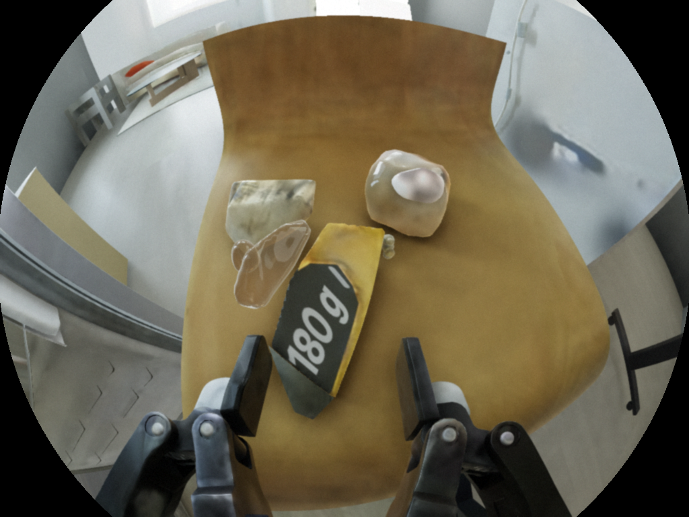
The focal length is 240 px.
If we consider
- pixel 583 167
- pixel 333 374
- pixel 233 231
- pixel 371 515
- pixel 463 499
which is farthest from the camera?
pixel 371 515

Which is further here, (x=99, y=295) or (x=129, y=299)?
(x=129, y=299)

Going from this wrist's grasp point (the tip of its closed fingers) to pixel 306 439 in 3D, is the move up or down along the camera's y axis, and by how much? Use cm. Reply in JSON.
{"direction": "down", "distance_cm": 5.8}

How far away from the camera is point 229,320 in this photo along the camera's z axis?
13.2cm

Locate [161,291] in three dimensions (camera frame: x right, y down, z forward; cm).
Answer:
(-73.1, 13.0, 75.3)

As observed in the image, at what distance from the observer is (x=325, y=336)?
0.108 m

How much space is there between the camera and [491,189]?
0.196 m

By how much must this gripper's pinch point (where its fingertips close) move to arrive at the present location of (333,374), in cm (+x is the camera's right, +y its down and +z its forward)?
(0.0, 1.6, 0.3)

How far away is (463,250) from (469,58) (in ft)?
0.816

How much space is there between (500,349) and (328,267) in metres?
0.121

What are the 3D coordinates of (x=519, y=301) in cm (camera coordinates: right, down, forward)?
(12.6, 3.1, 13.8)

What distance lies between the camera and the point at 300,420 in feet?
0.346

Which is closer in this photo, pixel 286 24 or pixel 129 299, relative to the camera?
pixel 286 24

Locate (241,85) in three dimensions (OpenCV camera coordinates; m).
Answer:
(-0.112, -0.188, 0.195)

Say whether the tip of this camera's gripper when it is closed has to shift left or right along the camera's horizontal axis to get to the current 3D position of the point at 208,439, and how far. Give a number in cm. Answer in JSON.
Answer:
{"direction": "left", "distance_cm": 3.3}

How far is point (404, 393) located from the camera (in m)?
0.078

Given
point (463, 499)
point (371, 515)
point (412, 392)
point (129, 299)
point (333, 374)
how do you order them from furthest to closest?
point (371, 515) > point (463, 499) > point (129, 299) > point (333, 374) > point (412, 392)

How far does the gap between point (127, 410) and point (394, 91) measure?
0.687 metres

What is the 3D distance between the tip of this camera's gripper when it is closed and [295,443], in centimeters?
6.4

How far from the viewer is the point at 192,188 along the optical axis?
3.337ft

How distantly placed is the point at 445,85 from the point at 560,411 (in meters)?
0.372

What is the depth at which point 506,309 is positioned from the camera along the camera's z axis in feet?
0.447

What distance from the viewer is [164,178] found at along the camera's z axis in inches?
42.56

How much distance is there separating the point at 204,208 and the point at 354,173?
39.23 inches

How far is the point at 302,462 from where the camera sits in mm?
94

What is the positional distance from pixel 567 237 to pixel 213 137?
1698 mm

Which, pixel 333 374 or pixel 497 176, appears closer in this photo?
pixel 333 374
